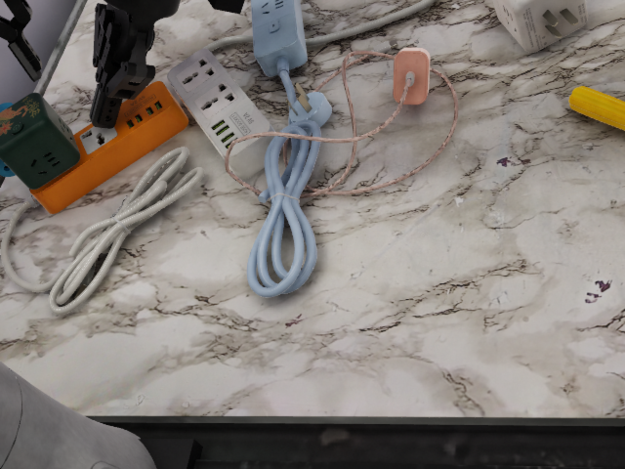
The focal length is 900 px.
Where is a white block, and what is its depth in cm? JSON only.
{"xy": [211, 94], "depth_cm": 82.0}
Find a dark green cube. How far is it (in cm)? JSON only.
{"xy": [38, 153], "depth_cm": 80.7}
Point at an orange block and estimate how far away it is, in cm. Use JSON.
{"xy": [156, 117], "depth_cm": 83.5}
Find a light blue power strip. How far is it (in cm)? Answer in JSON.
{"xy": [285, 21], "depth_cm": 83.4}
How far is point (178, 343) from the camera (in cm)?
70.2
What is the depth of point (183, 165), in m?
0.813
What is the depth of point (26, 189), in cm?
89.5
